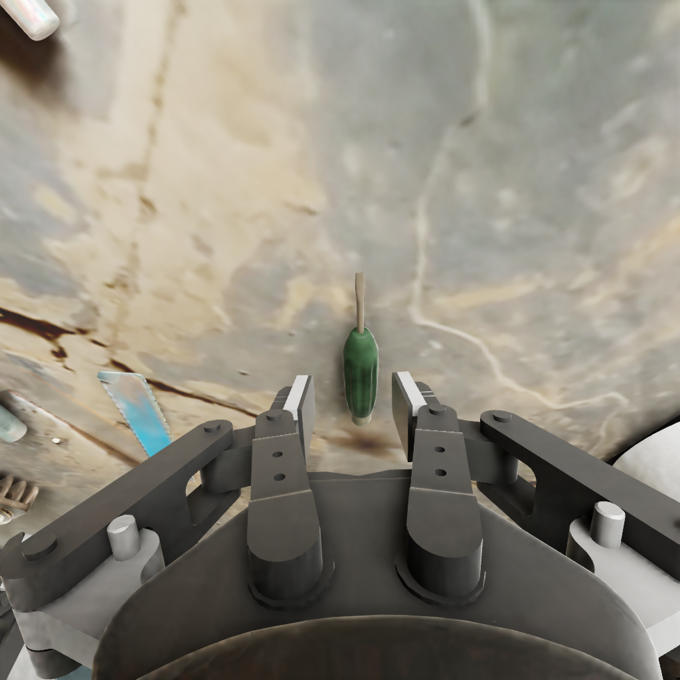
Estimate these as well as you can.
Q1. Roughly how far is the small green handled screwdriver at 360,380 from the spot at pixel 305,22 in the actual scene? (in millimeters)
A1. About 121 mm

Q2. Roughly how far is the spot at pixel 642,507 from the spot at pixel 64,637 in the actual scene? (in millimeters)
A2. About 111 mm

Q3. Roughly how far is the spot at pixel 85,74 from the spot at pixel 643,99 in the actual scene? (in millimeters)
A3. About 150 mm

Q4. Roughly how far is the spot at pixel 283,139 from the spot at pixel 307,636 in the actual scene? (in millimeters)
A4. About 114 mm

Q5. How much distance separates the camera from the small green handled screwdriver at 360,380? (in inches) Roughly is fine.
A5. About 6 in

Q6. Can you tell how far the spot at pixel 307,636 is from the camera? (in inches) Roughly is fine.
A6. About 1 in

